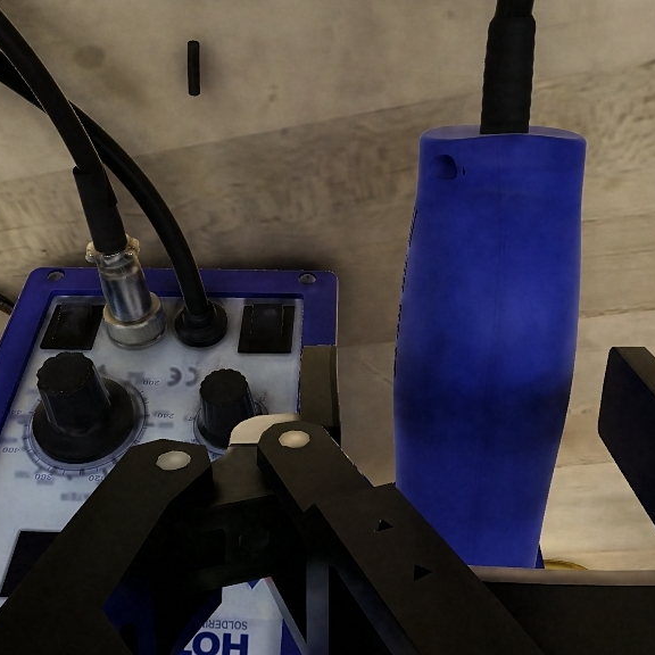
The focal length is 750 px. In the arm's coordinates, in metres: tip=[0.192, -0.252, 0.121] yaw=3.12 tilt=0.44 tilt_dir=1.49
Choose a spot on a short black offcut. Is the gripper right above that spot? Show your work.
Short black offcut: pixel (192, 46)
Going straight down, the gripper lands at: (453, 280)
Offset right in the picture ≈ -0.066 m
Offset up in the picture ≈ 0.043 m
Picture right, in the arm's axes = (cos(yaw), sin(yaw)) = (cos(3.12), sin(3.12)) = (-1.000, 0.022)
Picture up, in the arm's axes = (-sin(yaw), cos(yaw)) = (-0.022, -1.000)
Move = offset right × picture right + offset up × picture up = -0.066 × (-1.000, 0.022) + 0.043 × (-0.022, -1.000) = (0.065, -0.044) m
Target = tip + move = (0.192, -0.252) + (0.065, -0.044) = (0.257, -0.296) m
Distance to move = √(0.065² + (-0.044)²) = 0.078 m
Lined up (within 0.02 m)? 0.078 ≥ 0.02, so no
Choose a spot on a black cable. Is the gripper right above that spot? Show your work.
Black cable: pixel (173, 246)
Going straight down, the gripper lands at: (453, 280)
Offset right in the picture ≈ -0.075 m
Offset up in the picture ≈ -0.006 m (measured parallel to the ground, though from here the point appears above the landing spot)
Picture right, in the arm's axes = (cos(yaw), sin(yaw)) = (cos(3.12), sin(3.12)) = (-1.000, 0.022)
Picture up, in the arm's axes = (-sin(yaw), cos(yaw)) = (-0.022, -1.000)
Move = offset right × picture right + offset up × picture up = -0.075 × (-1.000, 0.022) + (-0.006) × (-0.022, -1.000) = (0.075, 0.004) m
Target = tip + move = (0.192, -0.252) + (0.075, 0.004) = (0.267, -0.248) m
Distance to move = √(0.075² + 0.004²) = 0.075 m
Lined up (within 0.02 m)? 0.075 ≥ 0.02, so no
